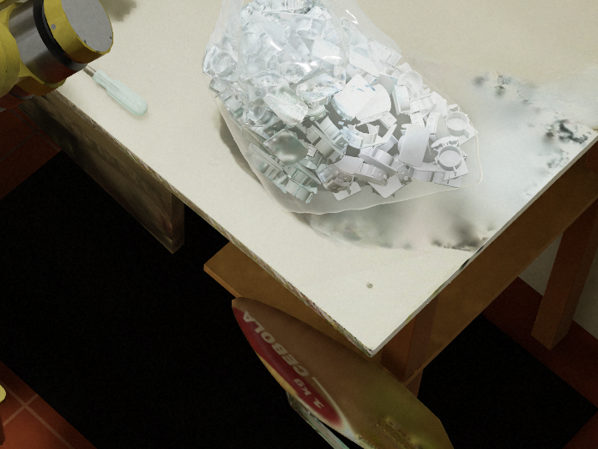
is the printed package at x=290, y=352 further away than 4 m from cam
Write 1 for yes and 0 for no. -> 0
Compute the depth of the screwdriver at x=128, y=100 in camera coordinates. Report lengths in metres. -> 2.06 m
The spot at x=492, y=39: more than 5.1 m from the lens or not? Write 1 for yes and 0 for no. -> 0
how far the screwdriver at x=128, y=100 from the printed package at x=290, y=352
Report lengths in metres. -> 0.37 m
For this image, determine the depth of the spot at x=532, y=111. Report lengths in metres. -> 2.10 m
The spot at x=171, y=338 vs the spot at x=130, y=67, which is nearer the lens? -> the spot at x=130, y=67
